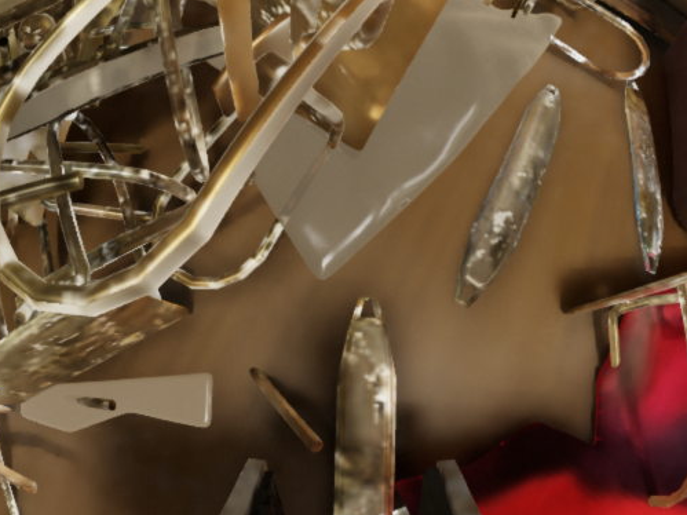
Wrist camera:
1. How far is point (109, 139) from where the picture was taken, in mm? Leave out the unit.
144
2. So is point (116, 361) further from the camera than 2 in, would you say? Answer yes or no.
Yes
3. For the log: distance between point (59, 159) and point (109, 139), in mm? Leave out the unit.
82
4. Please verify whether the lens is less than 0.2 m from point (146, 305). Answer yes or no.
Yes
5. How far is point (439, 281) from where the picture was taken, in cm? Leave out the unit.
12
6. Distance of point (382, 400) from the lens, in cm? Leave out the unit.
10
